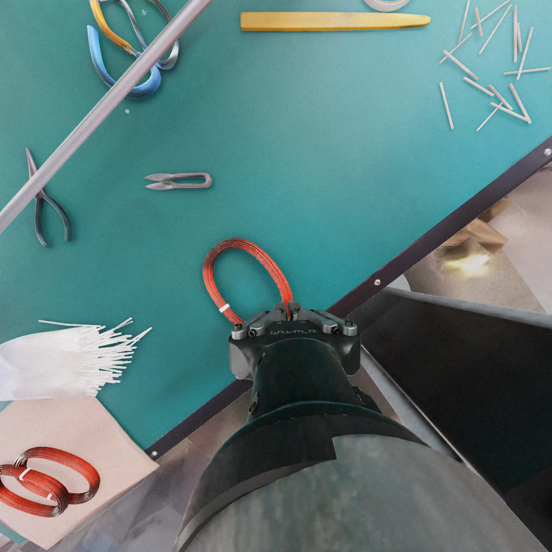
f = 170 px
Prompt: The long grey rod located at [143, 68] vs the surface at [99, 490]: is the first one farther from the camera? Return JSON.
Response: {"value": false}

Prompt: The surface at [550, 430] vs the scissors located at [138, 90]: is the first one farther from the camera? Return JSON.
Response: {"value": false}

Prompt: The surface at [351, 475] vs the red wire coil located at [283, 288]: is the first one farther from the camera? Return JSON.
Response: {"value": false}

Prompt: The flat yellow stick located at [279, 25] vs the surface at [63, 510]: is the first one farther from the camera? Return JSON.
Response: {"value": false}

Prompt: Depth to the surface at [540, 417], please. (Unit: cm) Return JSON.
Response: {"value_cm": 12.9}

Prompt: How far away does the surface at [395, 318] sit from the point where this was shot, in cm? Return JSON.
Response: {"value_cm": 35.2}

